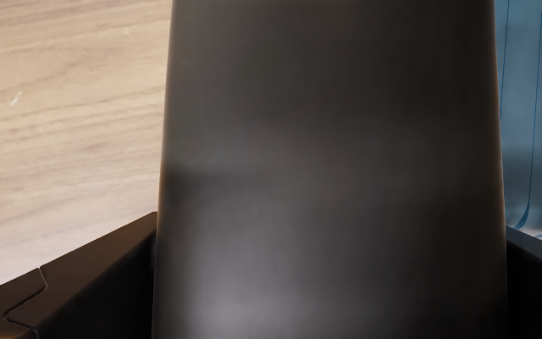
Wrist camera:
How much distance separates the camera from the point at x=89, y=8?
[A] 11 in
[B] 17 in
A
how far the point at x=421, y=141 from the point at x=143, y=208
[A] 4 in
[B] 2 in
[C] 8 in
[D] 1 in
C
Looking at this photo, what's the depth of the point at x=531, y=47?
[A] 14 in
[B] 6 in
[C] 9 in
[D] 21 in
B
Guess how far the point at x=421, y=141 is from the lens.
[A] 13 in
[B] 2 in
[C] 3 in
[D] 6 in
C
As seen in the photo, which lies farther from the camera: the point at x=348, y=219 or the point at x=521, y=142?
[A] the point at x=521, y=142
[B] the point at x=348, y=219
A
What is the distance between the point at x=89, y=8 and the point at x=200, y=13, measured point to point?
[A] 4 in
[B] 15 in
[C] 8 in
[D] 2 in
C
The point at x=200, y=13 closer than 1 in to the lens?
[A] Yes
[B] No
B
